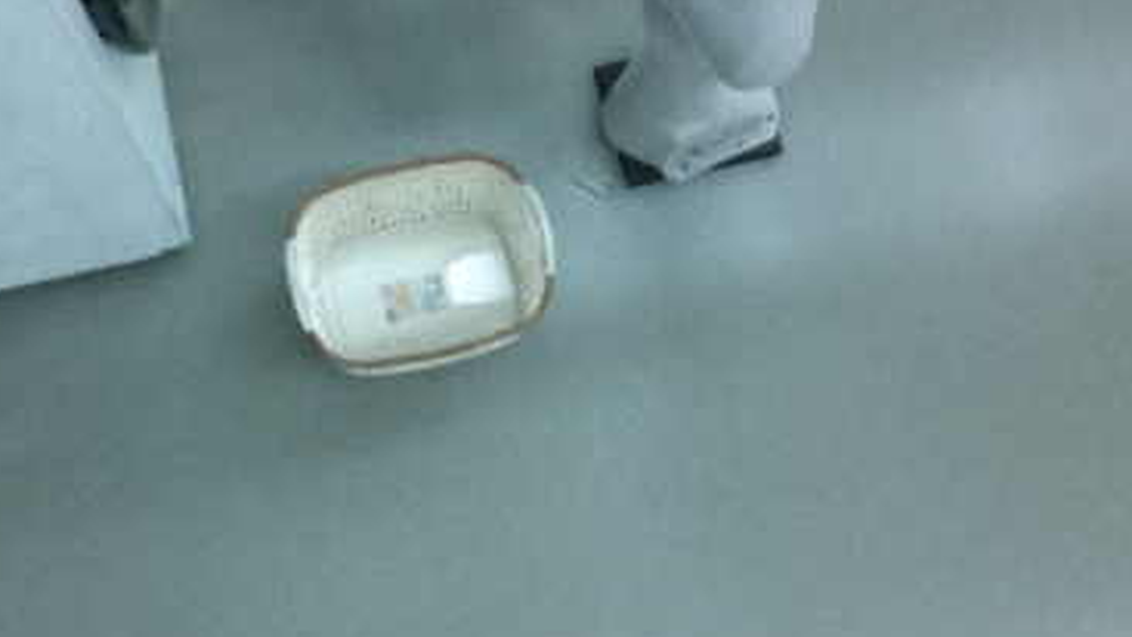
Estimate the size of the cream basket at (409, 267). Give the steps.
Real size ≈ 30.4 cm
Edge pixels: (290, 295), (550, 230)
Size in pixels = sqrt((550 - 290)^2 + (295 - 230)^2) = 268 px
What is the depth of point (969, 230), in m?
1.52
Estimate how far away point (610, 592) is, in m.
1.41
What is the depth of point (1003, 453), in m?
1.44
